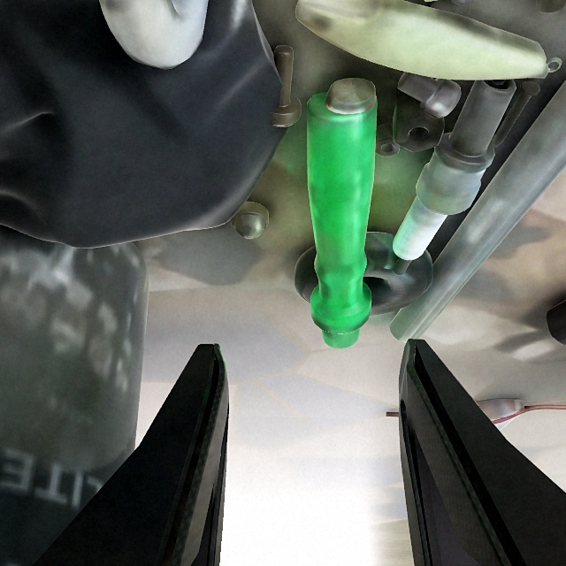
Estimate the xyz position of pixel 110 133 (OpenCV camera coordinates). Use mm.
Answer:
(-30, -26, 106)

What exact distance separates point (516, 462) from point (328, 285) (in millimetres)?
95

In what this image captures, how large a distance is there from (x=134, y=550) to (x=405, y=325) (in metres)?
0.172

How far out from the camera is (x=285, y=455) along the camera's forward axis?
1.485 ft

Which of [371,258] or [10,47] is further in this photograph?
[371,258]

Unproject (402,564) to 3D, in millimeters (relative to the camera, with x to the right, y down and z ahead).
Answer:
(249, 586, 1276)

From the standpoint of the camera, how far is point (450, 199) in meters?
0.153

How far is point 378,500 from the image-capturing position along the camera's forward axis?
61.9 cm

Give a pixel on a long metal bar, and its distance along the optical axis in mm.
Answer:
[548, 148], 143 mm

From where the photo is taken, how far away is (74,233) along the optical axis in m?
0.125

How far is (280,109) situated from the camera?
136 millimetres

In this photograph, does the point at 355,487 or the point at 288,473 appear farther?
the point at 355,487

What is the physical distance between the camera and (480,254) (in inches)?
7.20

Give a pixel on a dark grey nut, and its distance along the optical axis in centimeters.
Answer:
(406, 123), 13.9 centimeters

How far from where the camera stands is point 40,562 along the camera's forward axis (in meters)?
0.071

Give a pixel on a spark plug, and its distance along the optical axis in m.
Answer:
(447, 195), 0.152 m

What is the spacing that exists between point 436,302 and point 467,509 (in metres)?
0.135

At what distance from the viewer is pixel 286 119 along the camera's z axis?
13.6 centimetres

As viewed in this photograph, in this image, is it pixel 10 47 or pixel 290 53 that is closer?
pixel 10 47

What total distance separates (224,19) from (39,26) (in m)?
0.031
